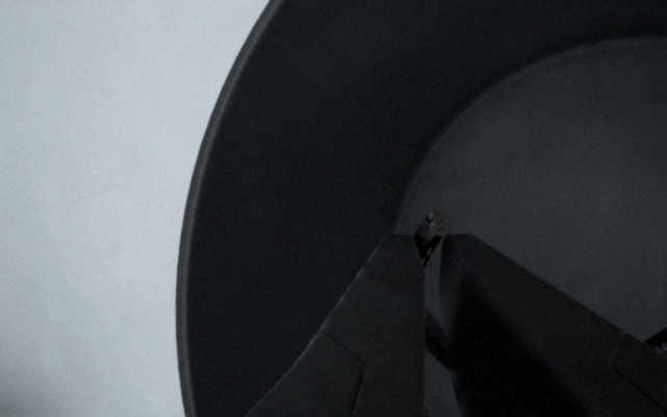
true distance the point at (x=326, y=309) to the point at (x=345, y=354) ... 158 mm
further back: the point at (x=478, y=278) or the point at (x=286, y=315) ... The point at (x=286, y=315)
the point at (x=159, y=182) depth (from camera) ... 317 mm
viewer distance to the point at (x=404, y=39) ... 194 mm
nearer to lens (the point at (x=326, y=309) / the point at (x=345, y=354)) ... The point at (x=345, y=354)
